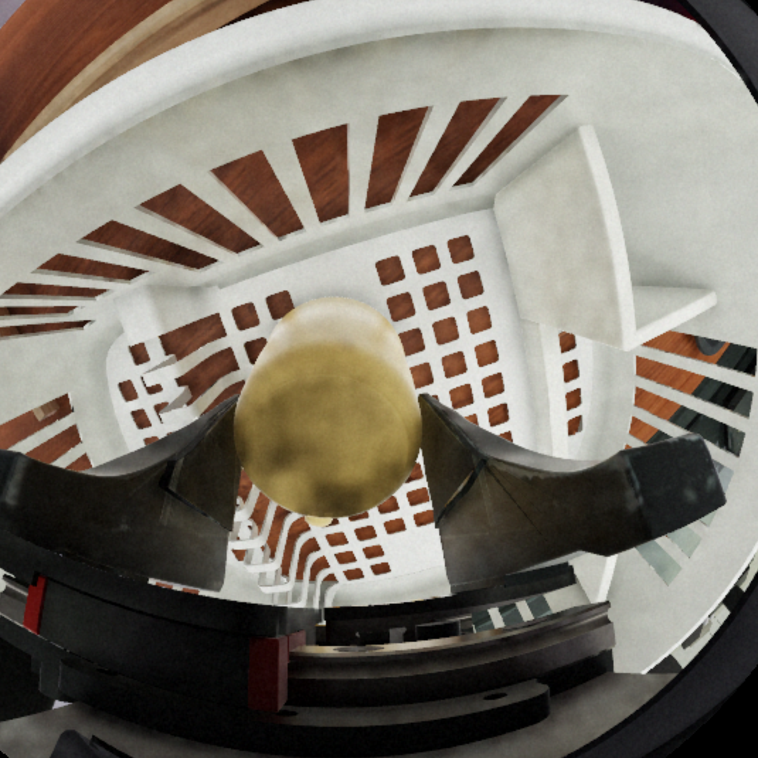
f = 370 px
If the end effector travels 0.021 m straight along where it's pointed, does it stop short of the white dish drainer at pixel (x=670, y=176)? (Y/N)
Y
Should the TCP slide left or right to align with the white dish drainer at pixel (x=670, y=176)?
Right, judging by the image.
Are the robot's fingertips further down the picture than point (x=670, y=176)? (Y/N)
Y.
